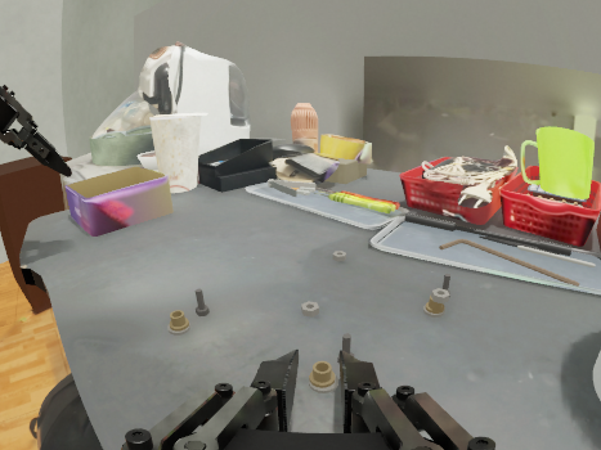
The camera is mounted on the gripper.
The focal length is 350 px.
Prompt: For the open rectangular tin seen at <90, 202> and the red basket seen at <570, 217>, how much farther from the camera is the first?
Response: Approx. 2.4 in

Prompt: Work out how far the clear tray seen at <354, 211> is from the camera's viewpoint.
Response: Approx. 17.4 in

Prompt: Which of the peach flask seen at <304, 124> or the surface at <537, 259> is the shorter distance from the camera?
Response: The surface at <537, 259>

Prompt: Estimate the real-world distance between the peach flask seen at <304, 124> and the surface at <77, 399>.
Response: Approx. 34.1 in

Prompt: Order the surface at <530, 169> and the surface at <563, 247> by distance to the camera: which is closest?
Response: The surface at <563, 247>

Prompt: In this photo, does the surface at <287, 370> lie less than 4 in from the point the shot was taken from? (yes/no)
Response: No

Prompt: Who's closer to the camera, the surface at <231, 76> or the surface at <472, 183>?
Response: The surface at <472, 183>

